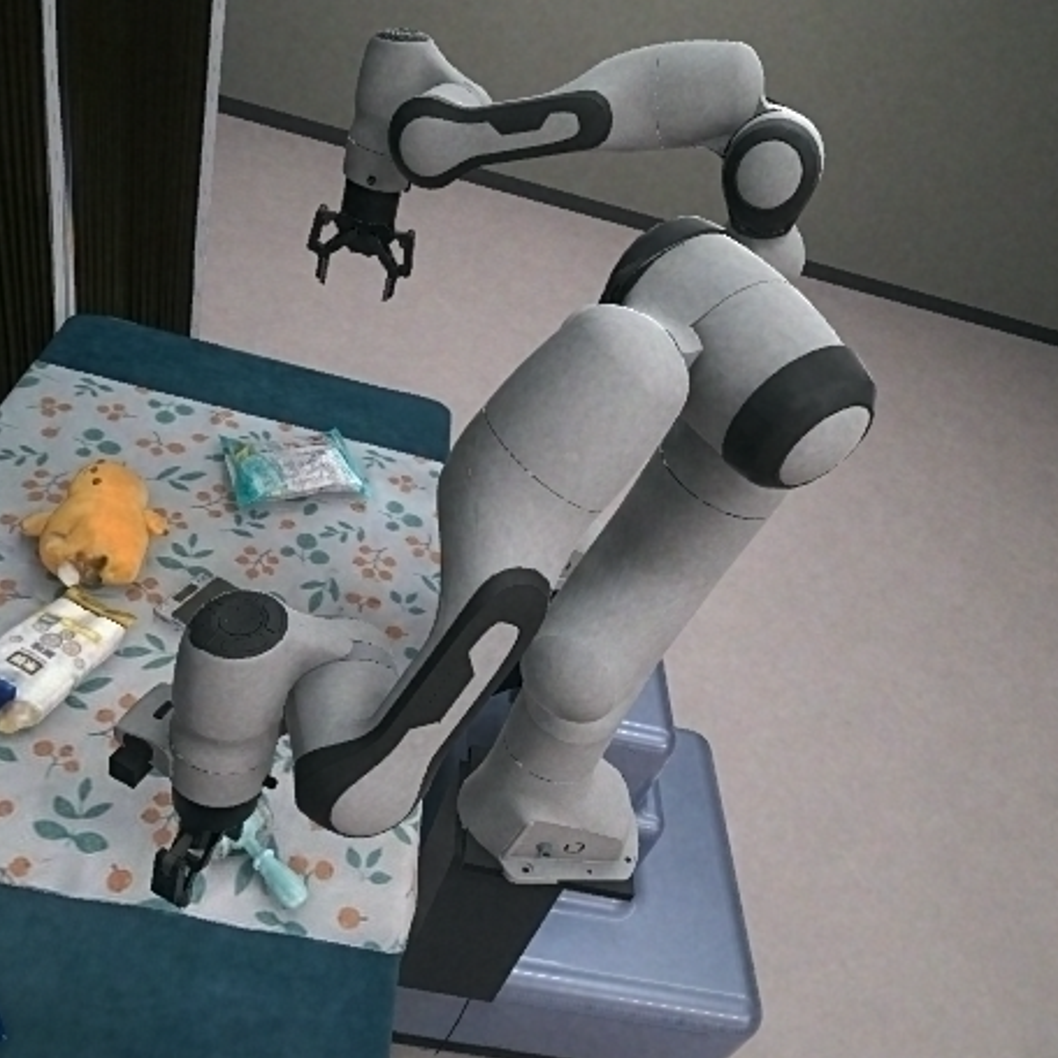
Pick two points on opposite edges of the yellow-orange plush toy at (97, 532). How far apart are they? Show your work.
Actual span ≈ 17.6 cm
Edges: (51, 572), (145, 491)
Apparent span = √((145 - 51)² + (572 - 491)²) = 124 px
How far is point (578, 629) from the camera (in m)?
0.82
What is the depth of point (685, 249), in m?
0.65
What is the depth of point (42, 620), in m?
1.13
